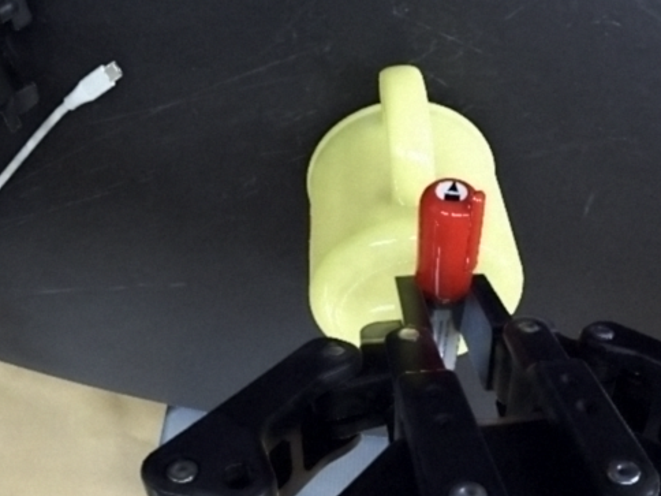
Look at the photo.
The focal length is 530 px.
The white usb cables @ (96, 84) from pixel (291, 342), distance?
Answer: They're about 21.9 centimetres apart.
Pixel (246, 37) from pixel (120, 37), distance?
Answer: They're about 5.8 centimetres apart.
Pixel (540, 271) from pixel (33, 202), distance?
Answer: They're about 31.3 centimetres apart.
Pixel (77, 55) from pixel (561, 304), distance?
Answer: They're about 32.9 centimetres apart.
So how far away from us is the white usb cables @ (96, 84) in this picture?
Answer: It's 22.3 centimetres away.
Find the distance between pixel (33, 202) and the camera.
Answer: I'd say 28.1 centimetres.
